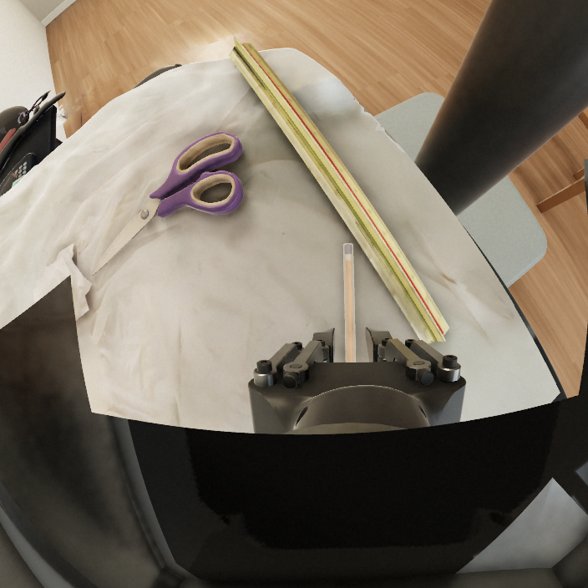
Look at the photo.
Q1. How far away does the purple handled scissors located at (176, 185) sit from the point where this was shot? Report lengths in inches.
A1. 10.2 in

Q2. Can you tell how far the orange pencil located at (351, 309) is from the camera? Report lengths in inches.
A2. 9.4 in

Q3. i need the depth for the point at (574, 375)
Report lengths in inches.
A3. 32.5 in

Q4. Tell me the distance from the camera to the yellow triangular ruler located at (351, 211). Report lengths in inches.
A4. 9.2 in

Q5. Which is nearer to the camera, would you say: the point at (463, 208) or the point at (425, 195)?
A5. The point at (425, 195)

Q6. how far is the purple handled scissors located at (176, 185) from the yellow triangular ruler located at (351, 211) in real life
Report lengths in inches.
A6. 6.1 in

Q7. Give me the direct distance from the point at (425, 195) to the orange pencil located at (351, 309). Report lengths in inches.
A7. 4.5 in

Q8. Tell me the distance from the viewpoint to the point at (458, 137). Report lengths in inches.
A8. 11.5 in

